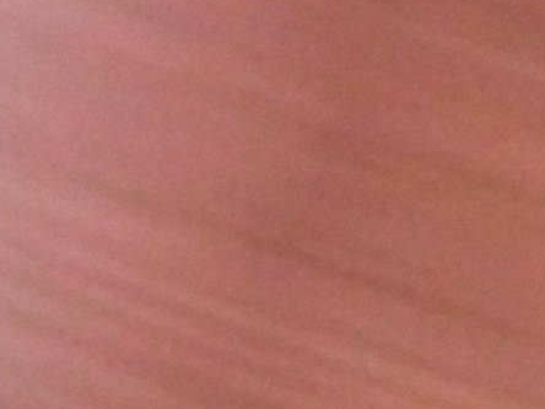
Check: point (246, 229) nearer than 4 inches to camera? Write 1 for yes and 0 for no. 0
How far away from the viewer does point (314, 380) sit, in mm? Roughly 150 millimetres
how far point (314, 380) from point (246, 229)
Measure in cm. Roughly 1.7 centimetres
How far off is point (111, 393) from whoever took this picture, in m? Roughly 0.151 metres
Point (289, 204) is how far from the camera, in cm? Roughly 14.5 centimetres
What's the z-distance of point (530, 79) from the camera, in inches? Roughly 5.5 inches
